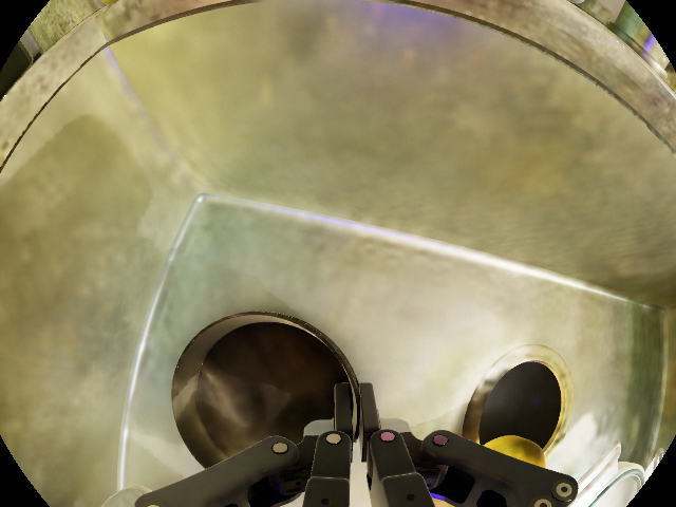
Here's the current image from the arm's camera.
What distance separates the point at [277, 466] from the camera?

roughly 6.2 cm

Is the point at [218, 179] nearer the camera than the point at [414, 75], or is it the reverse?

the point at [414, 75]

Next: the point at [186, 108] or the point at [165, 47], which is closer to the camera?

the point at [165, 47]

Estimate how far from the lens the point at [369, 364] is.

roughly 14.2 cm

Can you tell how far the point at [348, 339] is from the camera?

roughly 14.8 cm

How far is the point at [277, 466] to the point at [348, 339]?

roughly 9.1 cm

